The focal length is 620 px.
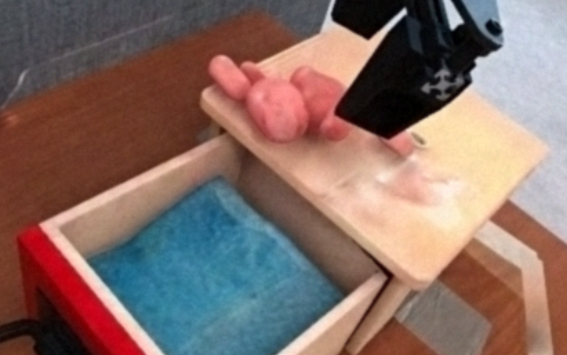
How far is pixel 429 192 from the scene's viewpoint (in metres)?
0.32

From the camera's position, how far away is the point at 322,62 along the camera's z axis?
1.233 feet

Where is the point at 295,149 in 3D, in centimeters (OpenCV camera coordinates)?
(0.7, -1.4, 32.1)

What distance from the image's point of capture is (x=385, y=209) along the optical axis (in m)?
0.31

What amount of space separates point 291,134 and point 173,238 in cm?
8.7

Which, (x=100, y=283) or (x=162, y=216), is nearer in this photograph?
(x=100, y=283)

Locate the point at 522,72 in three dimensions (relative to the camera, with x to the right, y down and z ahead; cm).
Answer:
(76.0, -33.2, 195.1)

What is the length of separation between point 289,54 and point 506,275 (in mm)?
223

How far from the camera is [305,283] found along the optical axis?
317 mm

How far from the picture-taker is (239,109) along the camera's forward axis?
0.33 metres

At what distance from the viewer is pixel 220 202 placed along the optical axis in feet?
1.13

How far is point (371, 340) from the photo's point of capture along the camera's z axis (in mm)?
377

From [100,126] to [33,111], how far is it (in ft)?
0.15

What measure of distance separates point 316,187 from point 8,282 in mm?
182

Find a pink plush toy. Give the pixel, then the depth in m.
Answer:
(309, 101), 0.315 m

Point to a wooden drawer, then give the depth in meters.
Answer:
(90, 318), 0.251 meters

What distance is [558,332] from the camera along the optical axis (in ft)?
1.36
